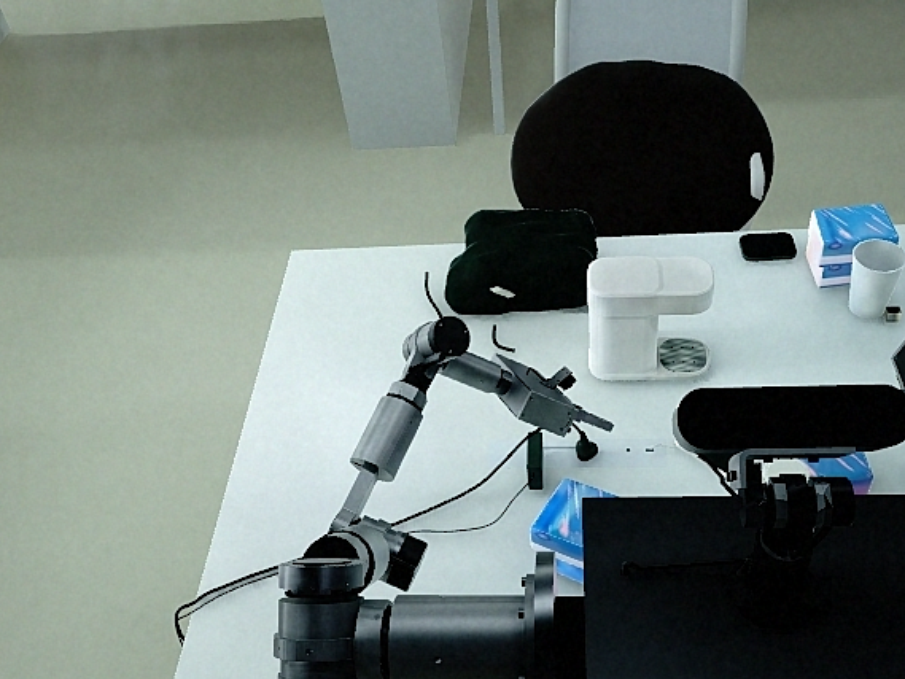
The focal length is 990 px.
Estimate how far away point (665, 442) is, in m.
1.622
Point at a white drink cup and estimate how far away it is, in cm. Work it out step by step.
Location: (888, 267)
Endpoints: (854, 314), (886, 240)
Apparent span = √((886 - 854)² + (314 - 240)²) = 81 px
True span ≈ 14.1 cm
Depth = focal length × true span / apparent span = 990 × 14.1 / 81 = 172.3 cm
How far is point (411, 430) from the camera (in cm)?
123.2
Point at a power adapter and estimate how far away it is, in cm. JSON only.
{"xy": [536, 482], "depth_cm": 156.4}
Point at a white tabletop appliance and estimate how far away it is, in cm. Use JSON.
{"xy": [630, 312], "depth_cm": 160.2}
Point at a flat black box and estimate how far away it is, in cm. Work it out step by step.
Location: (754, 247)
Endpoints: (739, 248), (795, 245)
Apparent span = √((795 - 739)² + (248 - 245)²) = 56 px
True span ≈ 10.5 cm
Depth = focal length × true span / apparent span = 990 × 10.5 / 56 = 185.6 cm
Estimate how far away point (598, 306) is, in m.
1.603
